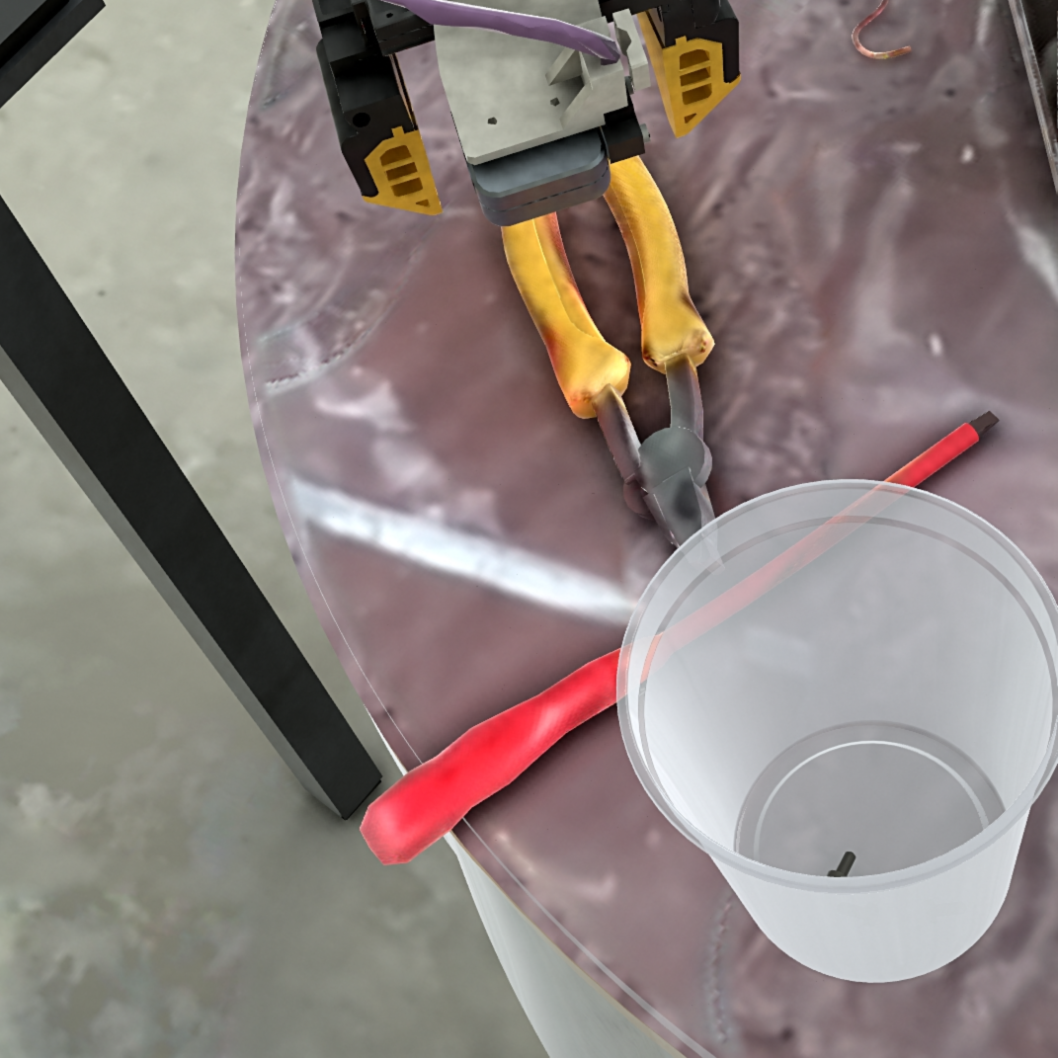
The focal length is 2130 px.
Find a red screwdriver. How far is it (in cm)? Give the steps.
Pixel: (420, 790)
Endpoints: (477, 724), (517, 776)
Size in the image = √((517 - 477)² + (776 - 724)²) = 66 px
Actual size ≈ 2.1 cm
Depth = focal length · actual size / size in the image = 2130 · 2.1 / 66 = 67.8 cm
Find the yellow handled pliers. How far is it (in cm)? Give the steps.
Pixel: (655, 255)
Endpoints: (561, 387), (705, 325)
Size in the image = √((705 - 561)² + (387 - 325)²) = 157 px
Actual size ≈ 5.5 cm
Depth = focal length · actual size / size in the image = 2130 · 5.5 / 157 = 74.6 cm
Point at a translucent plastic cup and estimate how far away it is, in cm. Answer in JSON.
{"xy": [846, 729], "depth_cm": 68.1}
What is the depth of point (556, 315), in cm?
76.7
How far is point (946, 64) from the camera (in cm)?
81.6
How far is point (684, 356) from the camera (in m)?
0.750
